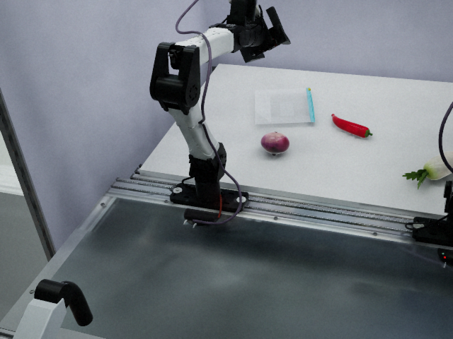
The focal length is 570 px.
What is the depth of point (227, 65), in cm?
215.9
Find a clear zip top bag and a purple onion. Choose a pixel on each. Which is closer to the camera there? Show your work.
Clear zip top bag: pixel (272, 105), depth ≈ 182.2 cm
Purple onion: pixel (267, 142), depth ≈ 159.9 cm
Compare the depths: 159.9 < 182.2
Closer: purple onion
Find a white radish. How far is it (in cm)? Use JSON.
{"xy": [437, 166], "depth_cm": 146.0}
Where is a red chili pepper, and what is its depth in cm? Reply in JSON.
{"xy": [338, 121], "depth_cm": 172.0}
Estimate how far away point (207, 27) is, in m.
2.110
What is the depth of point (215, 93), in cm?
198.1
